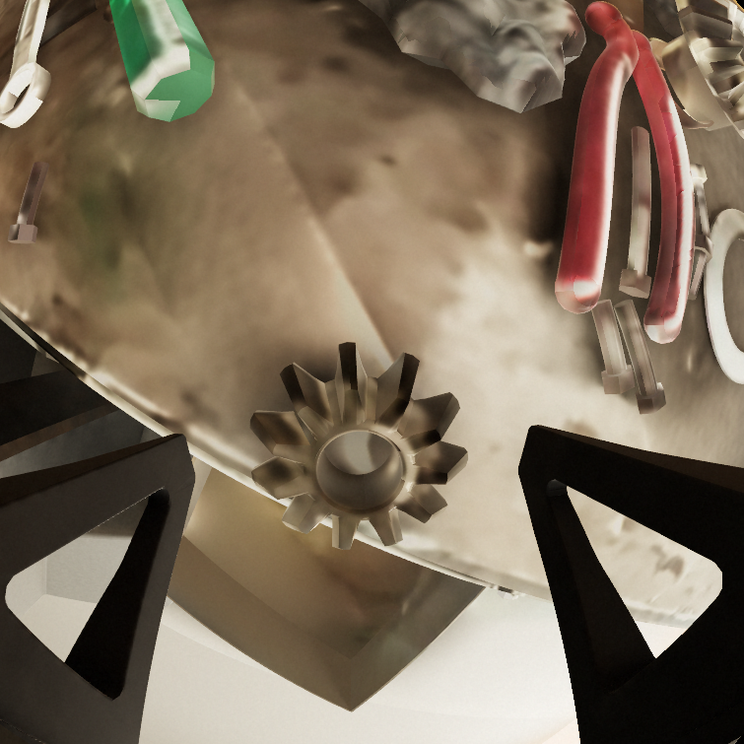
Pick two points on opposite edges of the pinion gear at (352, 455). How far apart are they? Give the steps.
True size ≈ 4.5 cm
Edges: (323, 520), (395, 360)
Size in pixels = sqrt((395 - 323)^2 + (520 - 360)^2) = 175 px
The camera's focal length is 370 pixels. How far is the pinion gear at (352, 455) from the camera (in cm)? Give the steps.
Distance from the camera = focal length * true size / size in pixels = 370 * 4.5 / 175 = 9.5 cm
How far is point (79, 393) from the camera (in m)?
0.41
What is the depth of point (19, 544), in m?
0.03
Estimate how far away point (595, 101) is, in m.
0.08
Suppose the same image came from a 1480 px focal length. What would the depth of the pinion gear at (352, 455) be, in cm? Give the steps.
Distance from the camera = focal length * true size / size in pixels = 1480 * 4.5 / 175 = 38.1 cm
